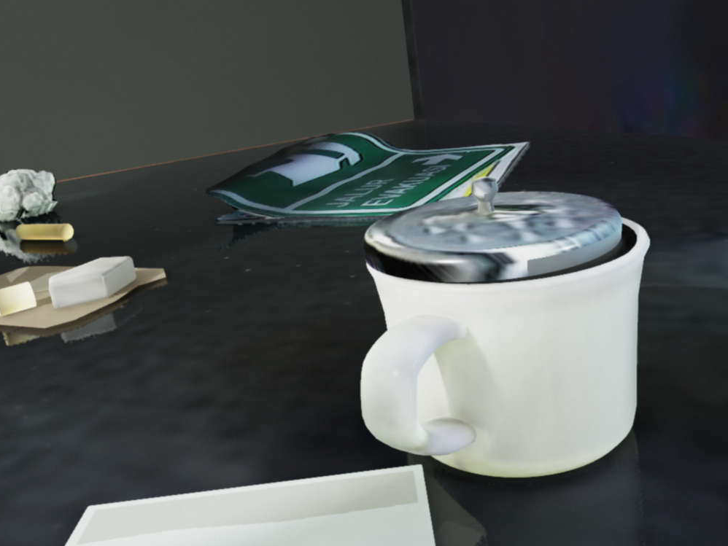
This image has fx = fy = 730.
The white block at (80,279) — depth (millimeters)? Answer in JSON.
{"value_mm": 420}
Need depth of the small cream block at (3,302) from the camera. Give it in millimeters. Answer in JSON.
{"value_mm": 418}
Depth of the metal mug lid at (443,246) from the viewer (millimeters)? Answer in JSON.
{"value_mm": 194}
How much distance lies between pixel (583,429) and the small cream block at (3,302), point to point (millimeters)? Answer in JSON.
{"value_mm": 346}
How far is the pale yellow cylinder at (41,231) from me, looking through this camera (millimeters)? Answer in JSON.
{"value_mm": 633}
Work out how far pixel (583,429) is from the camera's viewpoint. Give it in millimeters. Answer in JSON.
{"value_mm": 197}
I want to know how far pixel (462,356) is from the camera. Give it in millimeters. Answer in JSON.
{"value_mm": 193}
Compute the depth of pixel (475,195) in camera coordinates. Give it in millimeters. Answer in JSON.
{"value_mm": 212}
